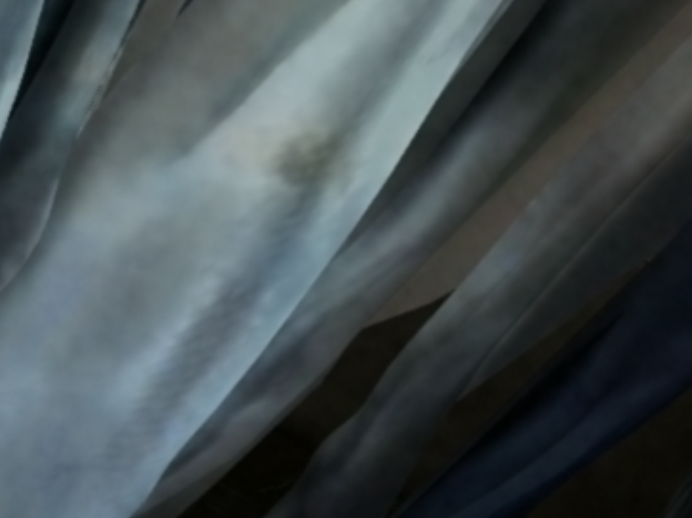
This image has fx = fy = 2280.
Can you tell how far the point at (658,58) is from the camera (cm)? Digits only.
65.8
Can you tell how far the point at (166,404) is from the camera (cm)? Digits only.
51.0
Can you tell how far the point at (115,277) is from the camera (cm)? Digits only.
49.3
Can you tell how far the point at (668,496) is from the camera (cm)? Digits only.
147.8
Can you tell how far the point at (10,349) is from the camera (cm)? Digits only.
50.9
